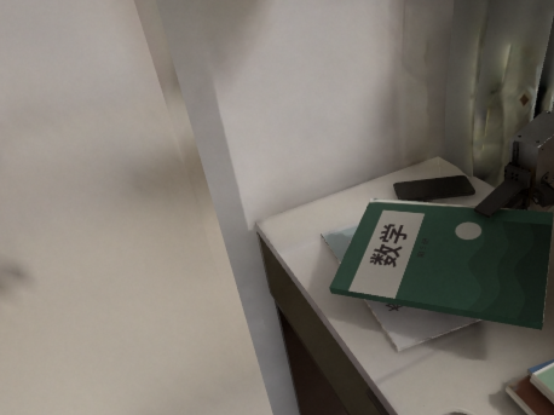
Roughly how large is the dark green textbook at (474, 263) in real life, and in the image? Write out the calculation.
Real size ≈ 26.1 cm
Edge pixels: (346, 250), (547, 271)
Size in the image = √((547 − 346)² + (271 − 250)²) = 202 px
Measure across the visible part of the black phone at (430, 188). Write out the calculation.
Real size ≈ 14.6 cm
Edge pixels: (395, 193), (471, 184)
Size in the image = √((471 − 395)² + (193 − 184)²) = 77 px
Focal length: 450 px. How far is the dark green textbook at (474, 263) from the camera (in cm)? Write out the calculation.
Distance from the camera = focal length × real size ÷ size in the image = 450 × 26.1 ÷ 202 = 58.1 cm
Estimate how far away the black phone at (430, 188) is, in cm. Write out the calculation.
Distance from the camera = focal length × real size ÷ size in the image = 450 × 14.6 ÷ 77 = 85.3 cm
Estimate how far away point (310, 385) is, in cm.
112.8
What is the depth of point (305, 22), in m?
0.699
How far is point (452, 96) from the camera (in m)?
0.866
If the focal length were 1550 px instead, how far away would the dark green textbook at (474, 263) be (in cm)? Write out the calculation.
Distance from the camera = focal length × real size ÷ size in the image = 1550 × 26.1 ÷ 202 = 200.3 cm
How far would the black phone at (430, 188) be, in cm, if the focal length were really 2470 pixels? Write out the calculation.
Distance from the camera = focal length × real size ÷ size in the image = 2470 × 14.6 ÷ 77 = 468.3 cm
